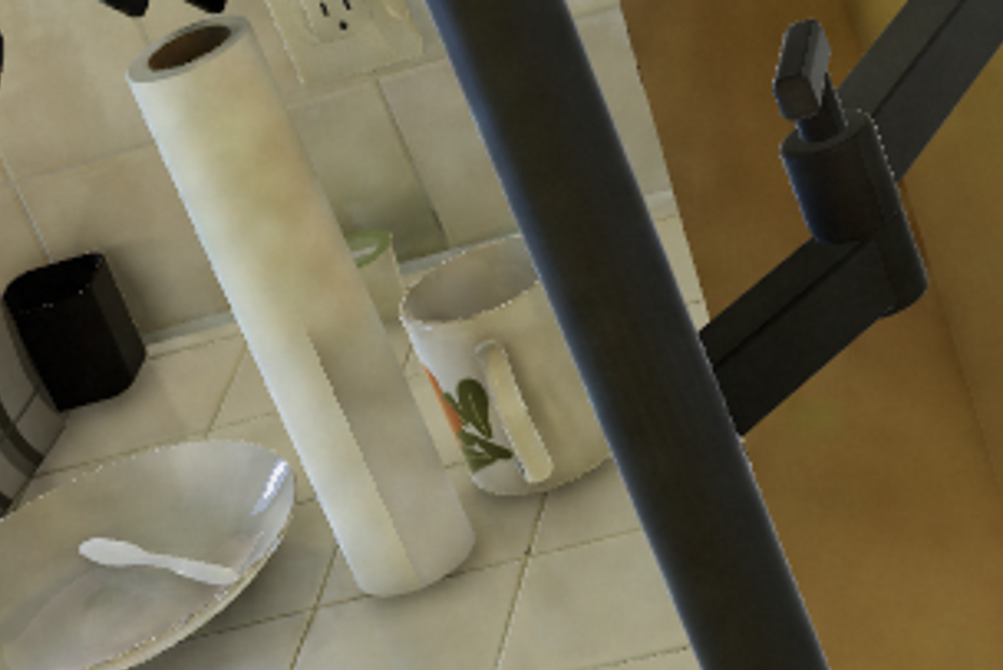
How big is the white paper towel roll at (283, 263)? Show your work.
True size ≈ 28.4 cm
Opposite edges: (179, 29), (425, 583)
Size in the image = sqrt((425 - 179)^2 + (583 - 29)^2) = 606 px
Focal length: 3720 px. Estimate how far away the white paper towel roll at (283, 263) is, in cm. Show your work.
Distance = focal length * true size / size in the image = 3720 * 28.4 / 606 = 174.3 cm
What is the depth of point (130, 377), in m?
2.095
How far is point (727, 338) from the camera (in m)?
0.924
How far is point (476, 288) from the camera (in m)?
1.826
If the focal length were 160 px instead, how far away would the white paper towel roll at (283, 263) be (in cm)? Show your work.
Distance = focal length * true size / size in the image = 160 * 28.4 / 606 = 7.5 cm
